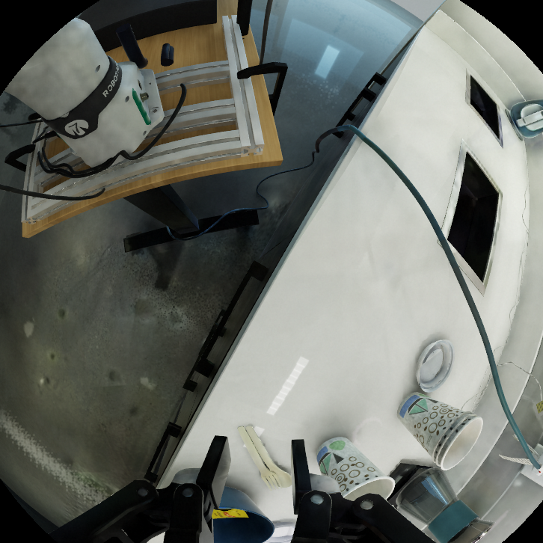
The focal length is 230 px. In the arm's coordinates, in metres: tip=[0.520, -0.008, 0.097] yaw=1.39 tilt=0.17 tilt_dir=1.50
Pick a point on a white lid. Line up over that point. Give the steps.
White lid: pixel (424, 368)
Spot straight below the gripper: (247, 354)
Error right in the image ≈ 0.284 m
Error up in the image ≈ -0.056 m
Image right, in the arm's axes = (cos(yaw), sin(yaw)) = (cos(1.39), sin(1.39)) = (0.180, 0.984)
Image up, in the arm's axes = (-sin(yaw), cos(yaw)) = (-0.984, 0.180)
Move = error right × image right + error up × image up = 0.284 × (0.180, 0.984) + (-0.056) × (-0.984, 0.180) = (0.106, 0.269) m
New position = tip + move = (0.520, -0.008) + (0.106, 0.269) = (0.626, 0.261) m
Length of the move = √(0.106² + 0.269²) = 0.289 m
Already lined up (within 0.02 m)? 0.289 ≥ 0.02, so no
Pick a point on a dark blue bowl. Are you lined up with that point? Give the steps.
Dark blue bowl: pixel (255, 527)
Spot straight below the gripper: (247, 354)
Error right in the image ≈ -0.010 m, ignoring height (the point only appears right of the landing spot because of the viewpoint)
Error up in the image ≈ -0.338 m
Image right, in the arm's axes = (cos(yaw), sin(yaw)) = (cos(1.39), sin(1.39)) = (0.180, 0.984)
Image up, in the arm's axes = (-sin(yaw), cos(yaw)) = (-0.984, 0.180)
Move = error right × image right + error up × image up = -0.010 × (0.180, 0.984) + (-0.338) × (-0.984, 0.180) = (0.331, -0.071) m
New position = tip + move = (0.520, -0.008) + (0.331, -0.071) = (0.851, -0.079) m
Length of the move = √(0.331² + (-0.071)²) = 0.339 m
Lined up (within 0.02 m)? 0.339 ≥ 0.02, so no
